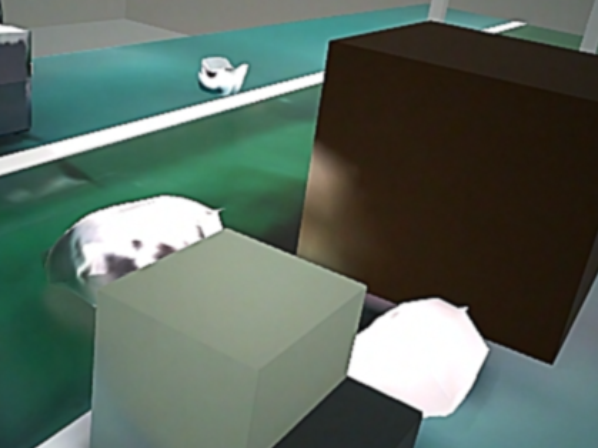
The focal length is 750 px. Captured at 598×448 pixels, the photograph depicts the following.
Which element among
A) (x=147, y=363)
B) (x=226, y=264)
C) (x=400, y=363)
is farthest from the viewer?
(x=400, y=363)

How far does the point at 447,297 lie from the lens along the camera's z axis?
2.567 feet

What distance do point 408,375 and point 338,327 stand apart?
17.9cm

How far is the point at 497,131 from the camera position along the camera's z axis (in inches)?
27.90

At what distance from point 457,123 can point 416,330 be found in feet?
0.669

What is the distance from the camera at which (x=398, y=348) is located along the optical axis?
25.03 inches

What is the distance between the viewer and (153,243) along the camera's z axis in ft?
2.278

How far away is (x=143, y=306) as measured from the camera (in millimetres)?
426

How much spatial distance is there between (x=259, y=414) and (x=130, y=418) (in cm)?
9.4

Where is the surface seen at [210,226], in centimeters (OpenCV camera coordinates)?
(-9.7, 0.3, 81.9)

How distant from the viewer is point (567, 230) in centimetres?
70.3

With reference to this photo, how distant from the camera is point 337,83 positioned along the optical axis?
77.4 centimetres

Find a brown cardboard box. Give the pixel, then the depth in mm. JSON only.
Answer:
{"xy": [475, 207], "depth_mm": 740}

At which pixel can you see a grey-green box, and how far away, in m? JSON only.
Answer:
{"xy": [254, 371], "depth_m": 0.389}

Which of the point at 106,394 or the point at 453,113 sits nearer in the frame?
the point at 106,394

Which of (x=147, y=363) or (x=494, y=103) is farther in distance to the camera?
(x=494, y=103)

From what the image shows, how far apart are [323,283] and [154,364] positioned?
12.3 cm

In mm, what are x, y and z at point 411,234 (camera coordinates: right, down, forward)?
(116, 11, 782)

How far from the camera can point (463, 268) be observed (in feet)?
2.509
